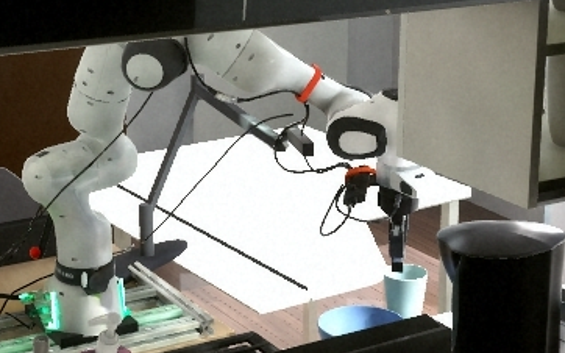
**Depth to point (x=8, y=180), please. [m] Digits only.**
3.42

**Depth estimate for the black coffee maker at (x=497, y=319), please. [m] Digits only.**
2.23

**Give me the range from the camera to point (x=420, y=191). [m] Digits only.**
2.41

